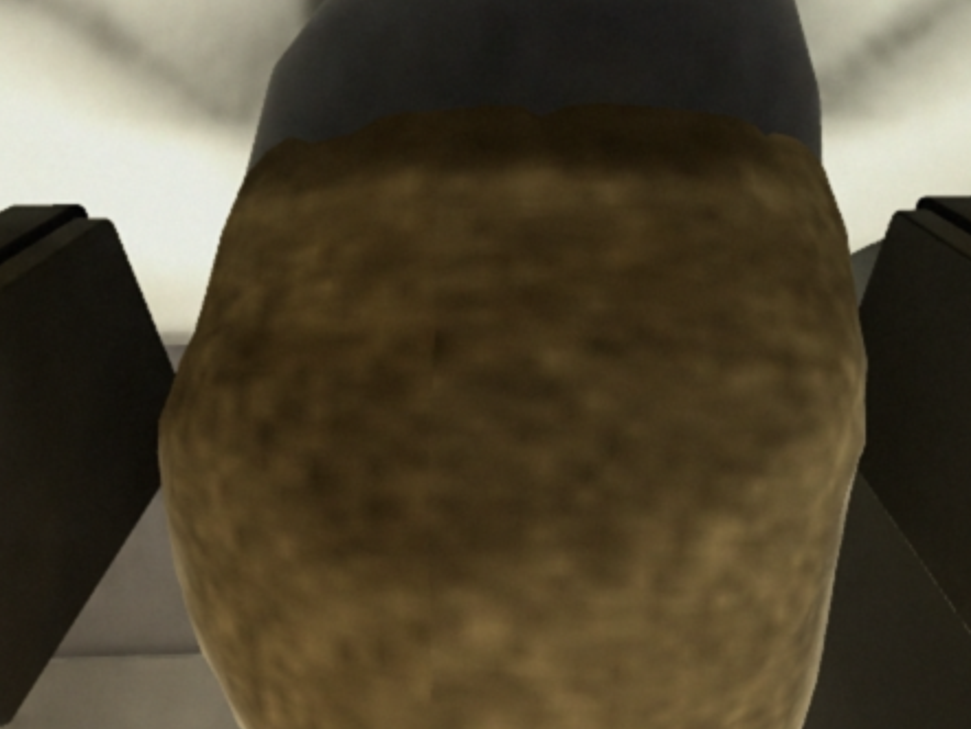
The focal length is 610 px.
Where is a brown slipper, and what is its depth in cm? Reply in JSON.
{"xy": [561, 378], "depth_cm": 3.5}
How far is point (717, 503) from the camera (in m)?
0.04
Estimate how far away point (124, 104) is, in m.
0.08
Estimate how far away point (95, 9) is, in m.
0.06
